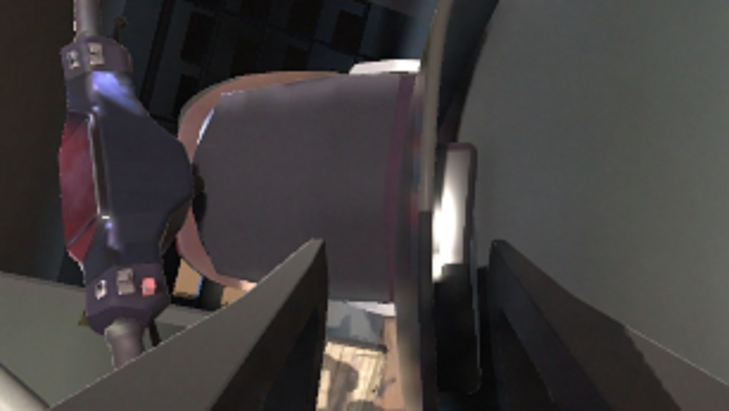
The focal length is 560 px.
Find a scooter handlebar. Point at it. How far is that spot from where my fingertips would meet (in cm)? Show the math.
Where the fingertips would meet: at (407, 262), depth ≈ 12.2 cm
Scooter handlebar: at (103, 198), depth ≈ 69.0 cm
Ahead = object depth - fingertip depth = 69.0 - 12.2 = 56.8 cm
Right of the fingertips ≈ -37.3 cm
Down from the fingertips ≈ -2.0 cm
Distance = sqrt(ahead^2 + right^2 + down^2) = sqrt(56.8^2 + (-37.3)^2 + (-2.0)^2) = 68.0 cm
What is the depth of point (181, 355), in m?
0.067
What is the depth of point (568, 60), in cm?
14.8
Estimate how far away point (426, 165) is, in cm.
11.2
